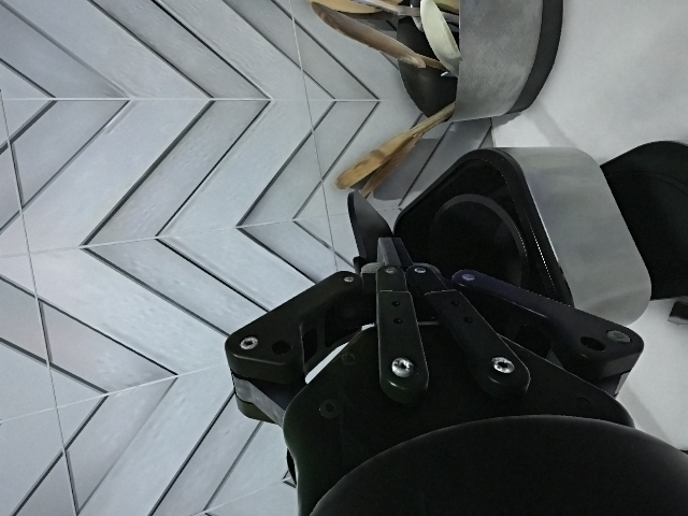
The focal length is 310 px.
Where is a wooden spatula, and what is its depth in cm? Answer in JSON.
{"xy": [341, 19], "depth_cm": 26.6}
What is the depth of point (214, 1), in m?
0.357
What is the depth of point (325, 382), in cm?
7.9
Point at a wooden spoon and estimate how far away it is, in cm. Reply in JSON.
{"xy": [368, 189], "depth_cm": 36.3}
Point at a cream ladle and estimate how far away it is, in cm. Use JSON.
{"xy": [435, 22], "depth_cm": 30.8}
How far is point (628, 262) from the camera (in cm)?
18.6
